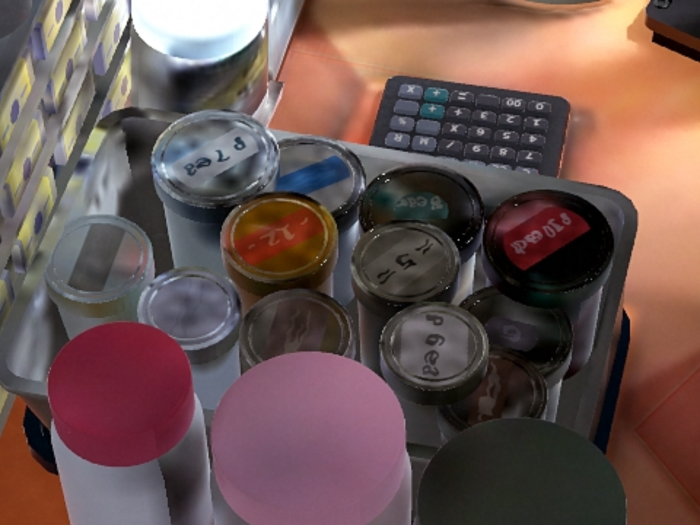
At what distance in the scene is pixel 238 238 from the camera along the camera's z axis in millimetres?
1130

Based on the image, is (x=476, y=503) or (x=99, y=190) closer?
(x=476, y=503)

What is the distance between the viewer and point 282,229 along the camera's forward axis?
113.3 cm

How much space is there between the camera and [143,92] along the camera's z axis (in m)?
1.246

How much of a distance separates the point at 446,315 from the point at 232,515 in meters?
0.180

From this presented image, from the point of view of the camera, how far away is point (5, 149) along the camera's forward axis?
3.644ft

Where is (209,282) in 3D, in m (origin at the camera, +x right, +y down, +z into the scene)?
(-0.074, 0.010, 1.113)

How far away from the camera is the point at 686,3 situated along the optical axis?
1.369m

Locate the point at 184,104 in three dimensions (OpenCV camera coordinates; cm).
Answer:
(-9.6, -9.2, 123.2)

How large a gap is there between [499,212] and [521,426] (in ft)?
0.665

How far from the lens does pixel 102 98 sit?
1259 mm

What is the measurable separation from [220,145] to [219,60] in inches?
2.24

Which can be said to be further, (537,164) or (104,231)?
(537,164)

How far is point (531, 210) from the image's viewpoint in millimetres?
1162

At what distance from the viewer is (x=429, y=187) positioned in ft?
3.856

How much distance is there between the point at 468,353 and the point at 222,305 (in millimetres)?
132

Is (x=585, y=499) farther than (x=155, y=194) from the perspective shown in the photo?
No

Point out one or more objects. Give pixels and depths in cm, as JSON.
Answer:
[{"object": "small jar", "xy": [562, 242], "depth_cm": 114.8}]
